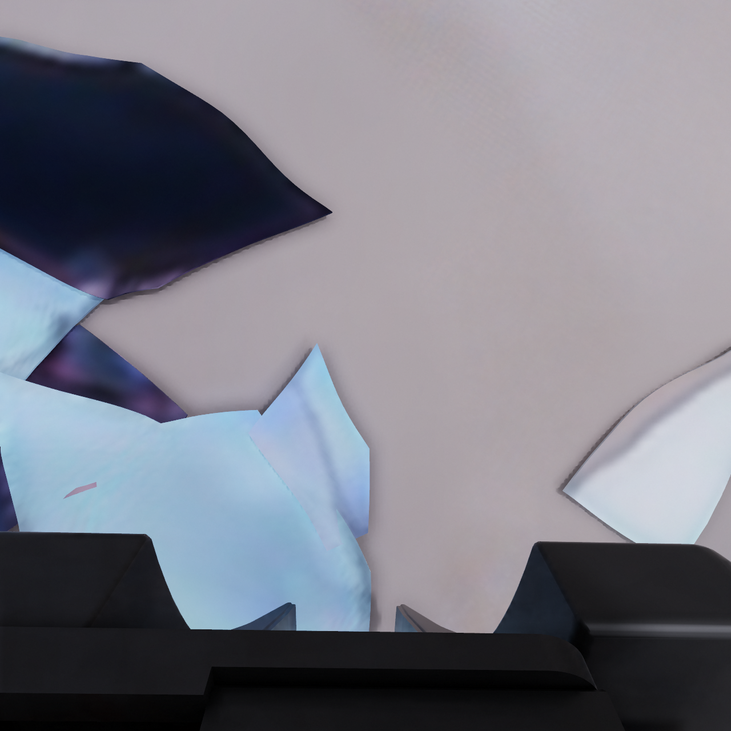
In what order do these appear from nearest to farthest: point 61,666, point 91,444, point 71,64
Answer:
point 61,666
point 91,444
point 71,64

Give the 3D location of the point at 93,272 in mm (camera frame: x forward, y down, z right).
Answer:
(170, -33, -95)

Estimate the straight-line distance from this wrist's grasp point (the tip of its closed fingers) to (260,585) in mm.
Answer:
30

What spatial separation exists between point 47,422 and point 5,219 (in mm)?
72

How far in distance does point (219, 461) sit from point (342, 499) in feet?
0.139

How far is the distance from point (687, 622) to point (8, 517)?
19.2 cm

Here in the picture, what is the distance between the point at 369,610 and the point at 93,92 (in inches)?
8.30

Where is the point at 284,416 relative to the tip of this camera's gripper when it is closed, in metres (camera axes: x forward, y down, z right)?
(0.014, -0.059, -0.021)

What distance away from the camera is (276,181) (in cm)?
17.8

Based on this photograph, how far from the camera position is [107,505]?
15.9 cm

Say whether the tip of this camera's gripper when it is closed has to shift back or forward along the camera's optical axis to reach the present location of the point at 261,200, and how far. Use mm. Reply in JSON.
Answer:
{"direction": "forward", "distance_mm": 29}

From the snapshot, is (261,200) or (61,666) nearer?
(61,666)

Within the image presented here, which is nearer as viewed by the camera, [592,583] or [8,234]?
[592,583]

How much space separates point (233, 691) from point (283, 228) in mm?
161

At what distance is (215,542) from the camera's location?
158 millimetres

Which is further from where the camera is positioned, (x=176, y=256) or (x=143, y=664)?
(x=176, y=256)

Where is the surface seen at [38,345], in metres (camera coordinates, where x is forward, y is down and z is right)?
(0.169, -0.007, -0.113)

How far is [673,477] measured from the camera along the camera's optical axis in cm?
16.8

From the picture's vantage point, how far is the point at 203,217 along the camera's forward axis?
175 millimetres

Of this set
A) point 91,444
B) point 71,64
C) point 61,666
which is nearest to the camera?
point 61,666

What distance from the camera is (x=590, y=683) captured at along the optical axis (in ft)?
0.119

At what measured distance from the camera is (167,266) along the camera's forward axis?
17.3 cm

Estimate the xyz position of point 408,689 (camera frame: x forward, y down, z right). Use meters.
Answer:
(0.035, 0.024, 0.003)

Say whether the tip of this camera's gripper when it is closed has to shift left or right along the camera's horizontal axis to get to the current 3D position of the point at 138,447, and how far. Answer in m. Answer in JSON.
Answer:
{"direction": "left", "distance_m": 0.068}

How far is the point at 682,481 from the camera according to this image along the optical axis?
0.168m

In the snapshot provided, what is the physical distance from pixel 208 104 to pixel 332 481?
0.144 m

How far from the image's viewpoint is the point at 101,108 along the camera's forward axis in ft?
0.595
